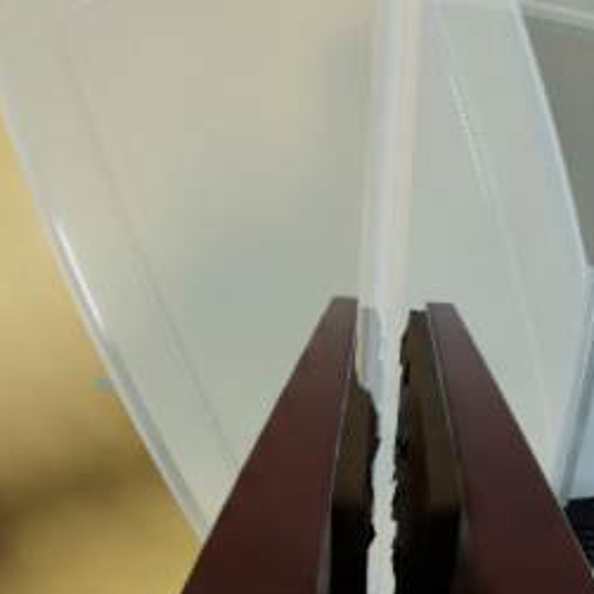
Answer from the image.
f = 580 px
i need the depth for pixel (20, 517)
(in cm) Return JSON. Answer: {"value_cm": 15.6}
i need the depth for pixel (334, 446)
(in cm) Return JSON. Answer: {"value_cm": 3.7}
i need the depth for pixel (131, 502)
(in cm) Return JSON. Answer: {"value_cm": 15.4}
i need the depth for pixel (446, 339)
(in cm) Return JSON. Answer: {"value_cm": 5.6}
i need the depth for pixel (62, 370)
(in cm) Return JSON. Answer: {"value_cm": 14.5}
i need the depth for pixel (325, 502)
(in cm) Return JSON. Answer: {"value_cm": 3.1}
